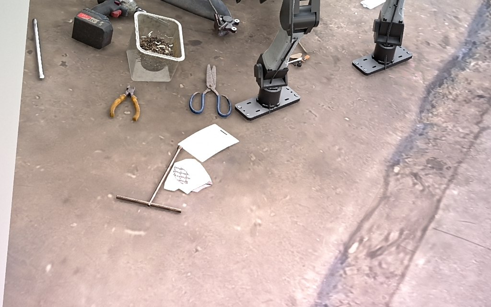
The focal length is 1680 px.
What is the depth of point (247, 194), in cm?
448.1
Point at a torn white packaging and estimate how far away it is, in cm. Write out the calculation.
Location: (188, 171)
Opposite edges: (170, 172), (210, 180)
Size in the image = √((210 - 170)² + (180 - 172)²) = 41 px
True size ≈ 11.1 cm
Depth = focal length × true size / size in the image = 1680 × 11.1 / 41 = 454.8 cm
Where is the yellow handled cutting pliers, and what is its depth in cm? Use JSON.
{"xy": [130, 90], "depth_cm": 472.8}
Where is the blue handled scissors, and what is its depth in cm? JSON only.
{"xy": [212, 76], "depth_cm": 485.0}
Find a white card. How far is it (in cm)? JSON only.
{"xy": [214, 137], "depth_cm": 463.5}
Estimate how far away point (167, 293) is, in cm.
414.2
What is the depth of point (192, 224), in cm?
435.3
